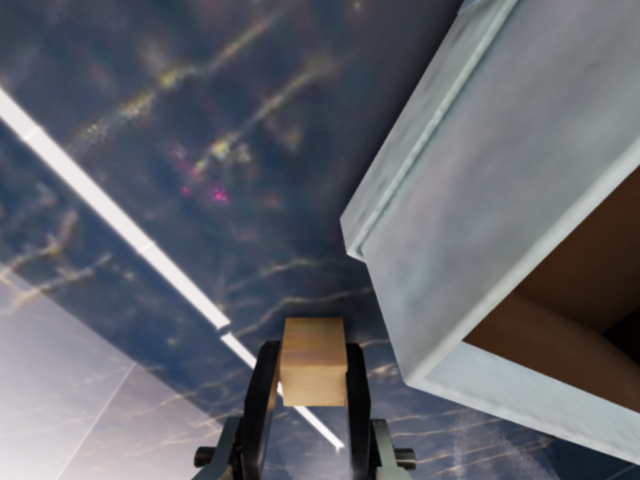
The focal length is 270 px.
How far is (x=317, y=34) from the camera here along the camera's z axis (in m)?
0.09

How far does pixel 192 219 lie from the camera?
11.5 cm

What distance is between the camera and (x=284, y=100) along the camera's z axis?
9.4cm

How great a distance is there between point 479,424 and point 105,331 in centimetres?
24.7

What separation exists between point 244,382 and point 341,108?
6.39 inches

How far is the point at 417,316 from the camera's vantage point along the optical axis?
47 mm

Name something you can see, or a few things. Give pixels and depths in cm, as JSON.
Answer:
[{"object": "small wooden cube", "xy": [304, 345], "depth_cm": 12.5}, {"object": "light blue box", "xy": [409, 141], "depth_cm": 7.5}]

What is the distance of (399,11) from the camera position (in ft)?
0.27

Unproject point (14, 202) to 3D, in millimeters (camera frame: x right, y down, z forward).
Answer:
(-125, -15, 110)

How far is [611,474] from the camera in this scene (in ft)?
0.52

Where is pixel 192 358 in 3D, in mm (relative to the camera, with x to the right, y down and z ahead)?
(-75, 69, 156)

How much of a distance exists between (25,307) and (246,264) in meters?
0.12

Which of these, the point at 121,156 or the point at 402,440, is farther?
the point at 402,440

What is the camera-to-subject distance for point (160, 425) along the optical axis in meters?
0.19

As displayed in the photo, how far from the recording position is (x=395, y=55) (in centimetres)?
8.8

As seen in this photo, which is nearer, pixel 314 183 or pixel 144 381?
pixel 314 183

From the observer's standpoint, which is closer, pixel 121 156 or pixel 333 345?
pixel 121 156

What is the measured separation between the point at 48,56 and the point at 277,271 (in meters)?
0.11
